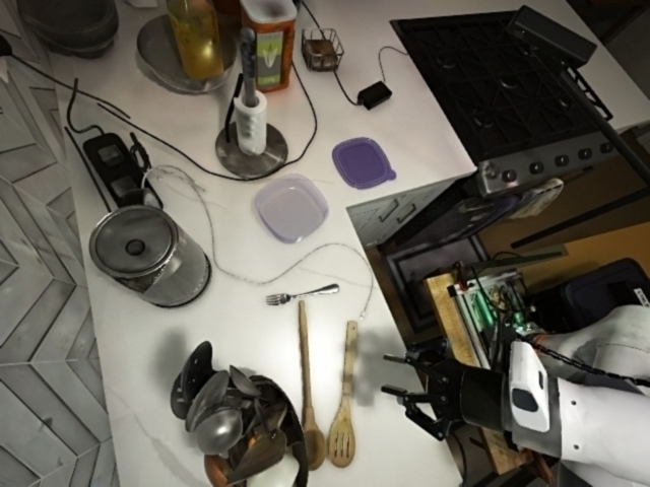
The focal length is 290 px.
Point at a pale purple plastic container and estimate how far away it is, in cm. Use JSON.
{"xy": [291, 200], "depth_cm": 78.5}
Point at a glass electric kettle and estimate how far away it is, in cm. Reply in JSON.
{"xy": [120, 247], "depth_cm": 43.6}
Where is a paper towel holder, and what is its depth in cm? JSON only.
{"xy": [260, 145], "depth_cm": 76.1}
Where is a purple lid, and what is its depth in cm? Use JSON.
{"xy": [359, 172], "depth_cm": 86.2}
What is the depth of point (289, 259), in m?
0.730
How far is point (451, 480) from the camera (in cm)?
63.6
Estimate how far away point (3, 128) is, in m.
0.501
